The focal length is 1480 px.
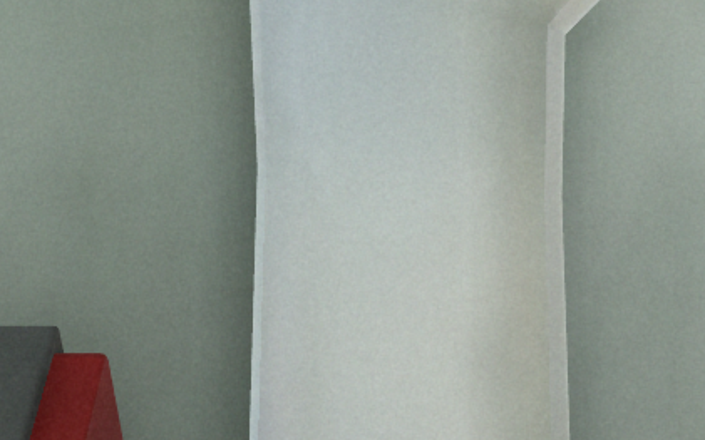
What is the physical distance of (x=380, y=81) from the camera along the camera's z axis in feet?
0.291

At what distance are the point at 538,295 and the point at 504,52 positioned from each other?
0.60 inches

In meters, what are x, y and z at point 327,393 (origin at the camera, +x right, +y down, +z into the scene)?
(-0.001, 0.010, 0.090)

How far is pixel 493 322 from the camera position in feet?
0.293

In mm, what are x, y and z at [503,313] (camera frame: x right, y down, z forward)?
(9, 6, 90)

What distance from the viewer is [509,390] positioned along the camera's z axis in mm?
90

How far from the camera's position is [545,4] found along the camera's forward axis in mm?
90

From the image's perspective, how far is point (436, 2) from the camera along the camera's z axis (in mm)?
88

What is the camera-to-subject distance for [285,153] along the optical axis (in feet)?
0.298

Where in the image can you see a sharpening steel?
(396, 168)

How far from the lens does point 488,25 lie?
0.088 meters

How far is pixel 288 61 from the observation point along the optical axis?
0.296ft
